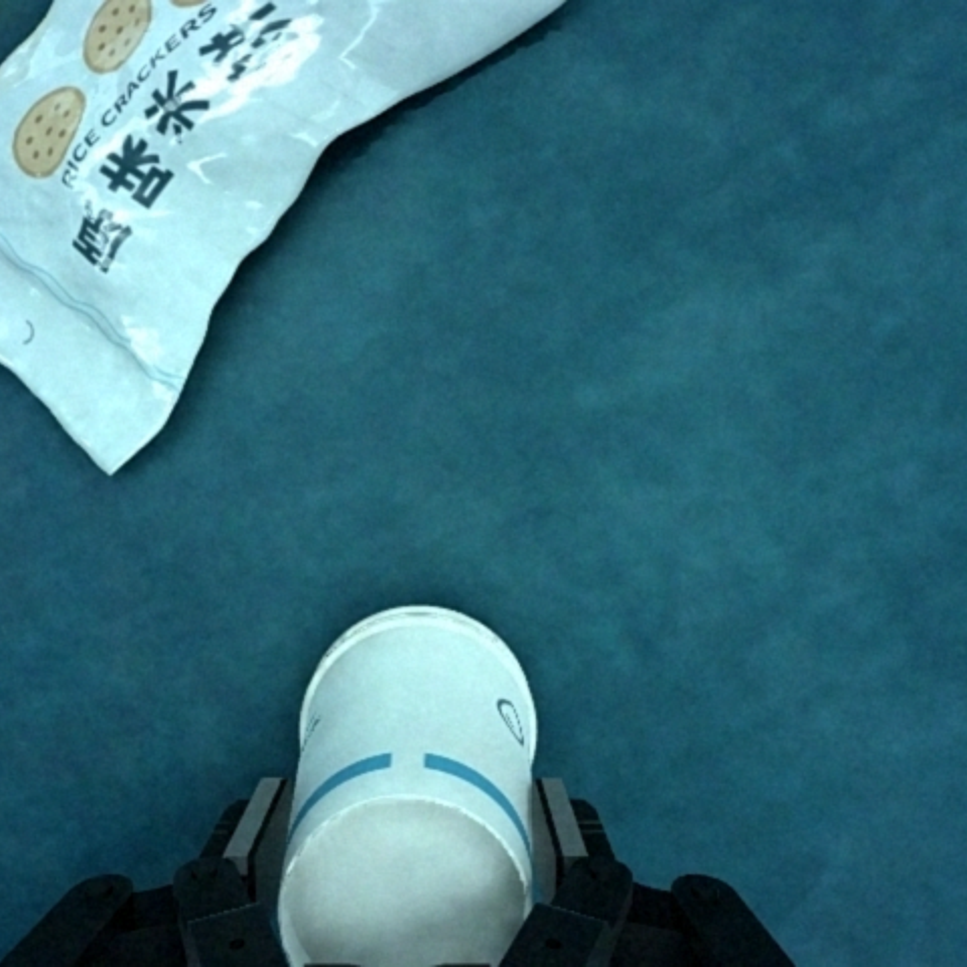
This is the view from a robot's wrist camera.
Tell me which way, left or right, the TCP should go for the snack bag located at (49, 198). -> Pretty sure it's left.
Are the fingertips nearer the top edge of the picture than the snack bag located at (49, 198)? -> No.
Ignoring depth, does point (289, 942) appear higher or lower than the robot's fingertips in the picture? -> In the picture, point (289, 942) appears lower than the robot's fingertips.
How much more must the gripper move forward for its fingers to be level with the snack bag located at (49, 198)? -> Around 2.0 inches forward.
